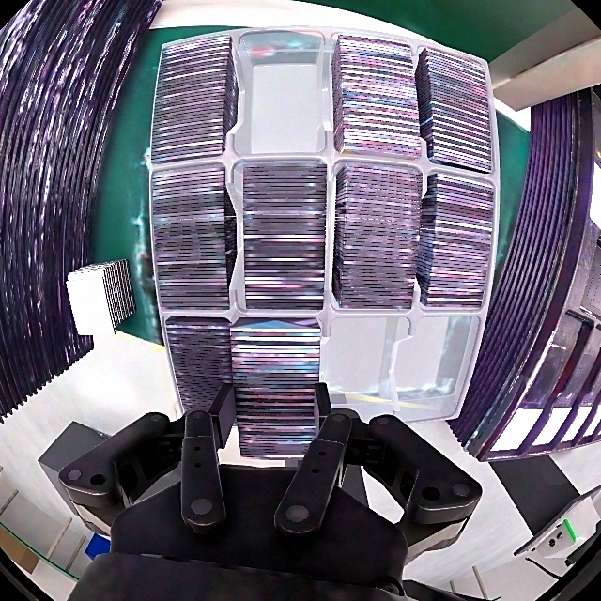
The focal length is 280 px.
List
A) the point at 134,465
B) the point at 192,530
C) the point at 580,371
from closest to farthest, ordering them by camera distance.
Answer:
1. the point at 192,530
2. the point at 134,465
3. the point at 580,371

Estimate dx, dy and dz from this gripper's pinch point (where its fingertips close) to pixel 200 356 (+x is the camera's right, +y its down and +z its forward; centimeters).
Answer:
(-5.4, -1.8, 2.4)

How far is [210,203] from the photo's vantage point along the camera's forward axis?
152mm

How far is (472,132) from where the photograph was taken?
13.8cm

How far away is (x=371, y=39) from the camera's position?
4.71 inches

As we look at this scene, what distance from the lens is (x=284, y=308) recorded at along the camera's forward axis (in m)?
0.172

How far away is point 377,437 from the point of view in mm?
99

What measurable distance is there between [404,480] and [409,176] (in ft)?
0.520

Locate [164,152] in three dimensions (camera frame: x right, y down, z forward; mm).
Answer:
(-84, -92, 142)

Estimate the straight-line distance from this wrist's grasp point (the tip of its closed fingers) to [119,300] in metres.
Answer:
0.149

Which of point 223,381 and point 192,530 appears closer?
point 192,530

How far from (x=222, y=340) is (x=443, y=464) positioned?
14.8 cm

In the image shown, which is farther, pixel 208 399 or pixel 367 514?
pixel 208 399

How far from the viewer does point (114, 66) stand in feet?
0.450

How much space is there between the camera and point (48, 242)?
149 millimetres

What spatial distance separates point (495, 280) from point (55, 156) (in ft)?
1.238

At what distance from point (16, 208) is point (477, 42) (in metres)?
0.435

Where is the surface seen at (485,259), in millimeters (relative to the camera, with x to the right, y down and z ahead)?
(130, -29, 164)

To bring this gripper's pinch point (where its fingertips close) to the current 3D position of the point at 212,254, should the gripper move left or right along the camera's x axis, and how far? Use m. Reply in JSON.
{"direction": "left", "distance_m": 0.038}

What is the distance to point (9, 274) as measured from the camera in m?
0.115

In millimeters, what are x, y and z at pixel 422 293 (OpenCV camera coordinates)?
(84, -5, 181)

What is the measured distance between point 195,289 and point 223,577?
6.34 inches

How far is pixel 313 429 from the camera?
0.509 ft

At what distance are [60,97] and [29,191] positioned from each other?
71 mm

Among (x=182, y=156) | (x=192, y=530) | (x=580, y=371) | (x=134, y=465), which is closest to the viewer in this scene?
(x=192, y=530)

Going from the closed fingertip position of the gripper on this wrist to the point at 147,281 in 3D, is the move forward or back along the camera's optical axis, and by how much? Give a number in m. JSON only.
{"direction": "forward", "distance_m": 0.056}
